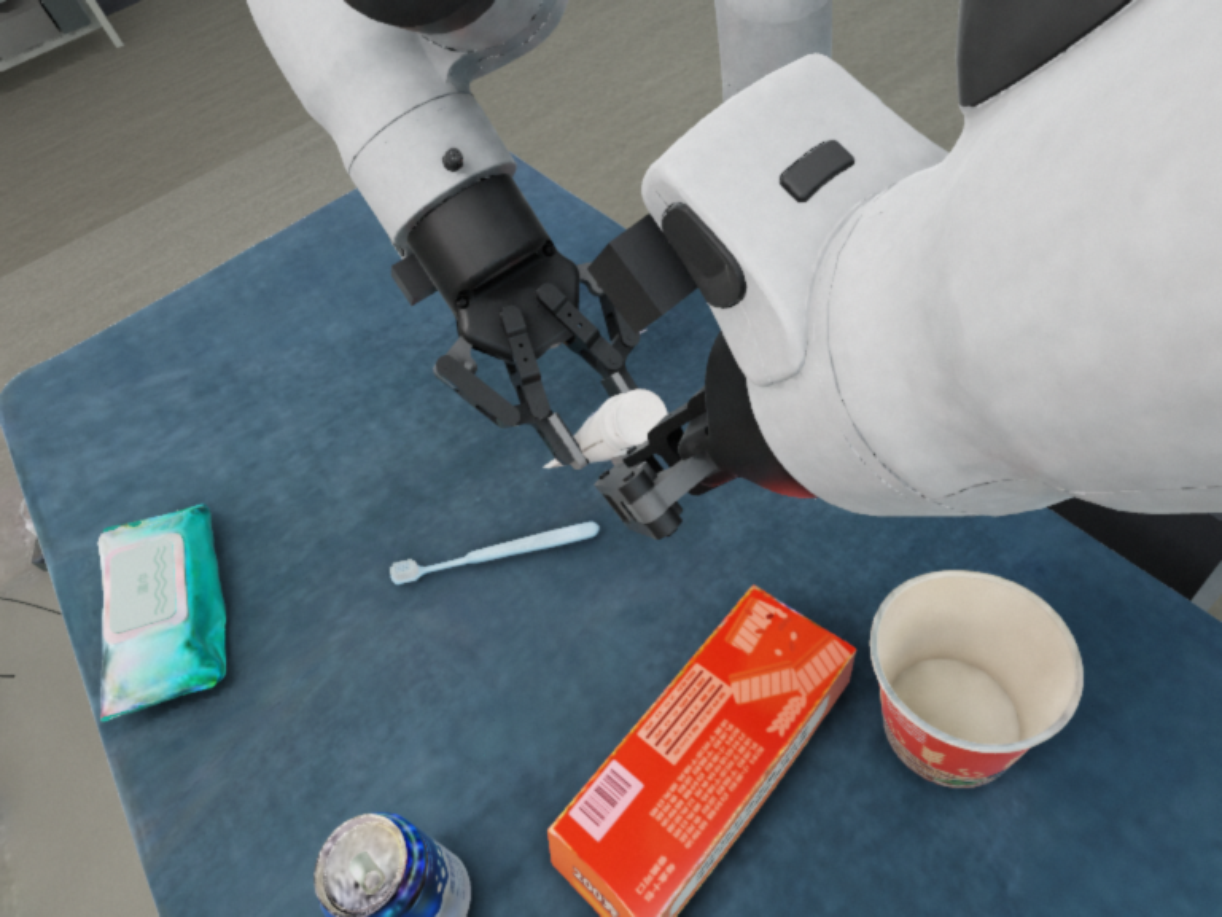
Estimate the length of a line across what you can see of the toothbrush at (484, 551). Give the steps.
Actual size ≈ 18.0 cm
Edges: (391, 574), (596, 525)
Apparent size = √((596 − 391)² + (574 − 525)²) = 211 px
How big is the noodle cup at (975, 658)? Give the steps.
Actual size ≈ 12.5 cm
Edges: (960, 570), (997, 776)
Apparent size = √((997 − 960)² + (776 − 570)²) = 209 px
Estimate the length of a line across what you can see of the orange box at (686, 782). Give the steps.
Actual size ≈ 23.2 cm
Edges: (587, 902), (817, 625)
Apparent size = √((817 − 587)² + (902 − 625)²) = 360 px
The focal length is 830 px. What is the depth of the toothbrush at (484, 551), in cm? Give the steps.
Distance from the camera = focal length × actual size ÷ apparent size = 830 × 18.0 ÷ 211 = 70.8 cm
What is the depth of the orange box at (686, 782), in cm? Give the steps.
Distance from the camera = focal length × actual size ÷ apparent size = 830 × 23.2 ÷ 360 = 53.5 cm
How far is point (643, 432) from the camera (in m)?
0.440
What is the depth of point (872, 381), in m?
0.183
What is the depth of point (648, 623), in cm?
65.3
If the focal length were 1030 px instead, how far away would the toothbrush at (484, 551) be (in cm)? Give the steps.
Distance from the camera = focal length × actual size ÷ apparent size = 1030 × 18.0 ÷ 211 = 87.9 cm
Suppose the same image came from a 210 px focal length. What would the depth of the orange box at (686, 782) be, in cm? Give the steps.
Distance from the camera = focal length × actual size ÷ apparent size = 210 × 23.2 ÷ 360 = 13.5 cm
